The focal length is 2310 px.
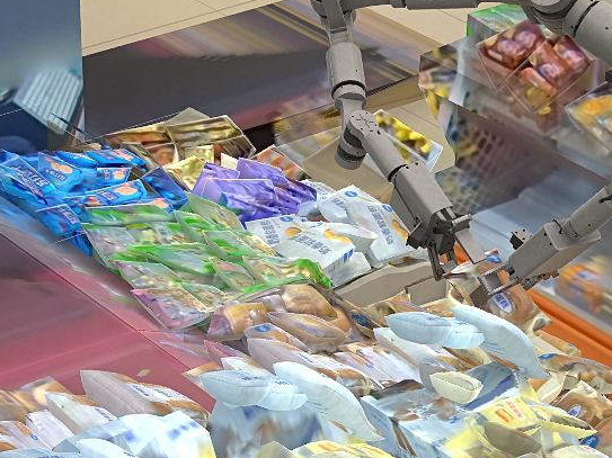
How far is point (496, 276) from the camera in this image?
3354mm

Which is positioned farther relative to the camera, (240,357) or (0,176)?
(0,176)

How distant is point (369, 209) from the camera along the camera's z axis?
12.200 ft

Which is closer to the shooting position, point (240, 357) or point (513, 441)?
point (513, 441)

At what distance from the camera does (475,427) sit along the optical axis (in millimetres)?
3056

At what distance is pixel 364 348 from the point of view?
3372 millimetres

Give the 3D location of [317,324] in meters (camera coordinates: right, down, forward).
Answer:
(0.016, 0.140, 3.372)

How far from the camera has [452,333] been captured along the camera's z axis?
3.134 metres

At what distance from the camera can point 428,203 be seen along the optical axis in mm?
3462

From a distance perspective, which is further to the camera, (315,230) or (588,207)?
(315,230)

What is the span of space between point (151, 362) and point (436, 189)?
0.553m

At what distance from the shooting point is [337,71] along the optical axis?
368.9 centimetres

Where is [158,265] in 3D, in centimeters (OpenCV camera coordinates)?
(-22.8, 5.6, 356.1)

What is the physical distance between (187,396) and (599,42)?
97.8 centimetres

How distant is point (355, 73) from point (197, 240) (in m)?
0.368

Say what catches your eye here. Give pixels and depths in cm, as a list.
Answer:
- white food packet (365, 241): 366.8 cm
- pale blue snack bag (448, 337): 314.2 cm
- green snack bag (265, 276): 349.7 cm

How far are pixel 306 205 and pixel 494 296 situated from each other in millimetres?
531

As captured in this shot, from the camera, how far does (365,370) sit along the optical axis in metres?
3.303
